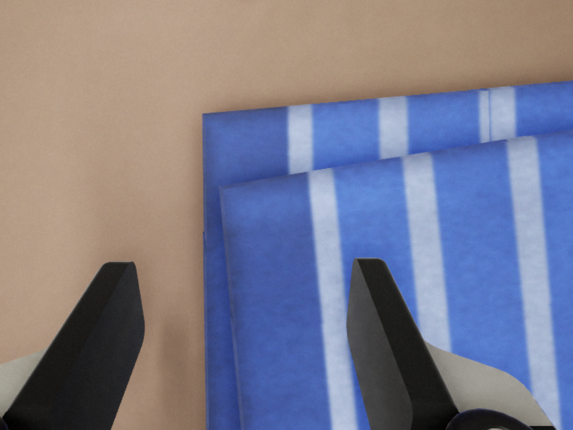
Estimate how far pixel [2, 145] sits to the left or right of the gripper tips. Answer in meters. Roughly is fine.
Left 0.07 m.
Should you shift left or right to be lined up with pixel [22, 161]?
Left.
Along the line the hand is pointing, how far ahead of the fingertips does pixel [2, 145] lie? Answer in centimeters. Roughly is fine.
4 cm.
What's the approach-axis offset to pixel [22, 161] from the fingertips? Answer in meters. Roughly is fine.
0.04 m.
